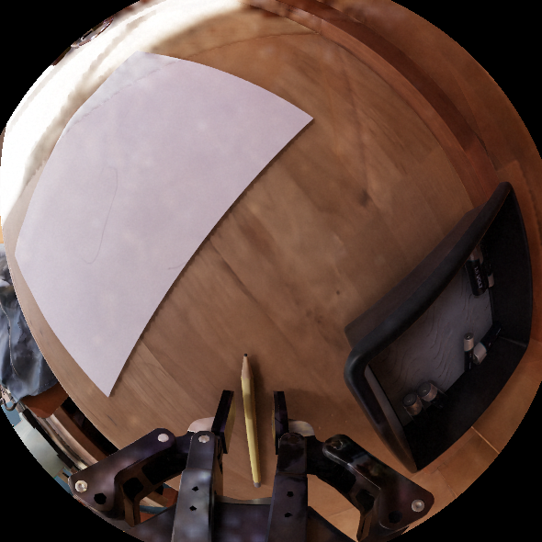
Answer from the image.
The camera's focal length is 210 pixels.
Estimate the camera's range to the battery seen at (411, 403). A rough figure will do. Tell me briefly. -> Maybe 4 inches.
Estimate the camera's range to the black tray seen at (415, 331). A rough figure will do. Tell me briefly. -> Maybe 5 inches.
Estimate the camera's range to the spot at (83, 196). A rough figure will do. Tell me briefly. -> Maybe 4 inches.
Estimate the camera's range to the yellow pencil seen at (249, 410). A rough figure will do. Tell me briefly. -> Maybe 5 inches.
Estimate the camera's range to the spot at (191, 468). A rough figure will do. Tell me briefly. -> Maybe 2 inches.
